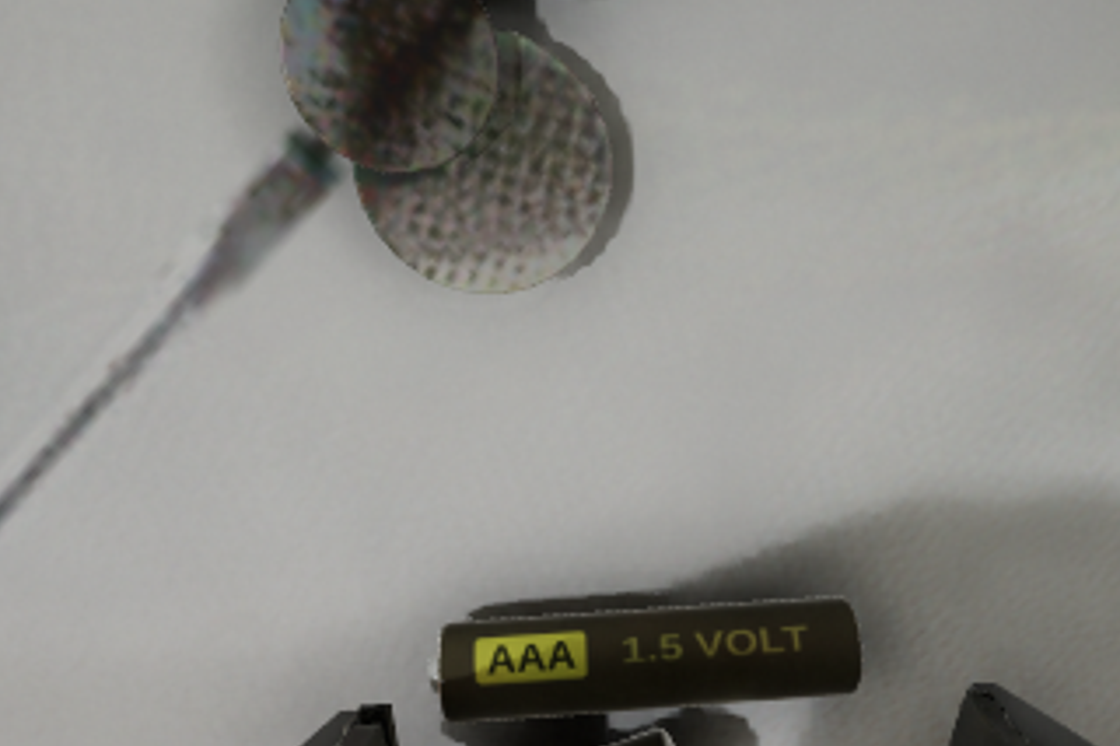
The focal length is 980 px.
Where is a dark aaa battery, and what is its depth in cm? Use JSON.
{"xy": [701, 649], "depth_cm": 9.9}
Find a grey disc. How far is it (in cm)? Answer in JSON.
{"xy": [379, 71], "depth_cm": 8.1}
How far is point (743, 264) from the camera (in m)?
0.094
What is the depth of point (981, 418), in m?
0.102
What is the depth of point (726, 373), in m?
0.098
